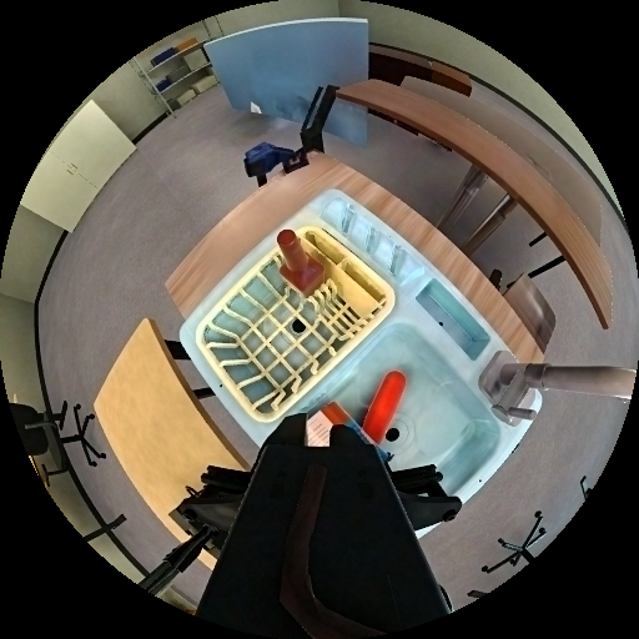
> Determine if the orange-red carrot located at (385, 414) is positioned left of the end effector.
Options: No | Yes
No
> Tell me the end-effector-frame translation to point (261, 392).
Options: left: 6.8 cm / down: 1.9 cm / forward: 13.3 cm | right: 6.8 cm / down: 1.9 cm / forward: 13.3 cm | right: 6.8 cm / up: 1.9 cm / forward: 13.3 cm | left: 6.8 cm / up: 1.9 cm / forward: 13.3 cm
left: 6.8 cm / down: 1.9 cm / forward: 13.3 cm
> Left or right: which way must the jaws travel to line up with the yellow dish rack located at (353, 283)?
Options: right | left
right
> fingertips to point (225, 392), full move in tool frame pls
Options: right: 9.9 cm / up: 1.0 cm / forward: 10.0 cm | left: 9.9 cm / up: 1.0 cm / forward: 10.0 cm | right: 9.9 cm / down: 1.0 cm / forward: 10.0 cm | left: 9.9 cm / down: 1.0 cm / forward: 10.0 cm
left: 9.9 cm / down: 1.0 cm / forward: 10.0 cm
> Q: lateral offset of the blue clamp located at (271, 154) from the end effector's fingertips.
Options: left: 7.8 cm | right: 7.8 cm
left: 7.8 cm
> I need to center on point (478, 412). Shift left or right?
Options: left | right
right
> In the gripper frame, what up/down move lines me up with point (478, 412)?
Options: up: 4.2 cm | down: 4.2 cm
down: 4.2 cm
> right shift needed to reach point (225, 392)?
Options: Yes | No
No
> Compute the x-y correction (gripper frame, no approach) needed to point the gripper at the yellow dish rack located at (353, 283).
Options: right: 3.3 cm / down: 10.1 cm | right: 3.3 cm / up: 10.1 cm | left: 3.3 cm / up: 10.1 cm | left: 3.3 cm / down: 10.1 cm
right: 3.3 cm / up: 10.1 cm
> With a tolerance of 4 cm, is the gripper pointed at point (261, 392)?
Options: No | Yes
No
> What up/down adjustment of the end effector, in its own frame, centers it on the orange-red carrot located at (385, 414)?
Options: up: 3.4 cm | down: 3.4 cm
down: 3.4 cm
